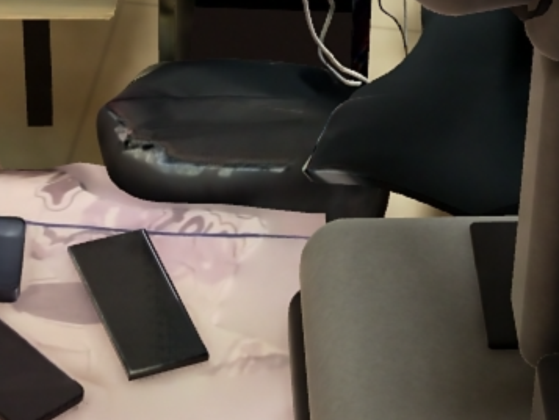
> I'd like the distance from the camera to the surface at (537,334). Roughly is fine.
The surface at (537,334) has a depth from the camera of 2.1m.
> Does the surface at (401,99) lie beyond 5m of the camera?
no
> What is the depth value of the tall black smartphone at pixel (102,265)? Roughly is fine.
The distance between the camera and the tall black smartphone at pixel (102,265) comes out to 2.5m.
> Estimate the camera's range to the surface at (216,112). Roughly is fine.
Seen from the camera, the surface at (216,112) lies at a depth of 2.5m.
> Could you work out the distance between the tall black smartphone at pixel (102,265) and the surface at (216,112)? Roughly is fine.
In the real scene, the tall black smartphone at pixel (102,265) and the surface at (216,112) are separated by 0.2m, point to point.
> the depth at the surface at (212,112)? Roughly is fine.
The distance between the lens and the surface at (212,112) is 2.5m.
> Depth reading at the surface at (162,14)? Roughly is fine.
The surface at (162,14) sits 2.6m from the camera.
